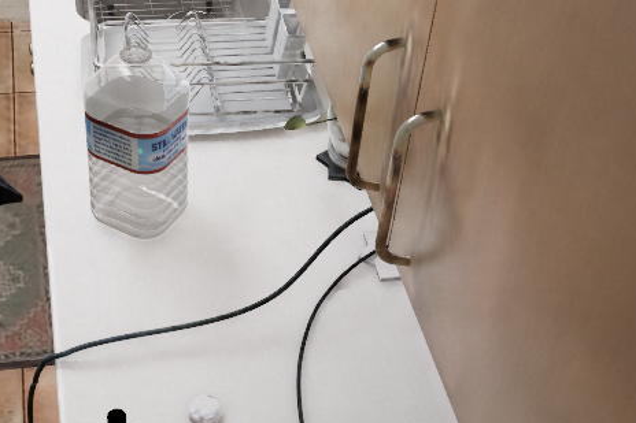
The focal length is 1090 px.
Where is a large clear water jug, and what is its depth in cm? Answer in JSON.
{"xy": [145, 196], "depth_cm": 157.3}
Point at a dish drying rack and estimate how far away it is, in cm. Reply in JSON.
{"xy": [214, 92], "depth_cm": 184.2}
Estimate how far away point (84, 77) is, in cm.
191.8
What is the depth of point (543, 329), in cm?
71.3
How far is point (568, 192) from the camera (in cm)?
66.2
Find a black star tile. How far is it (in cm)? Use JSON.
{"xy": [339, 174], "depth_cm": 177.4}
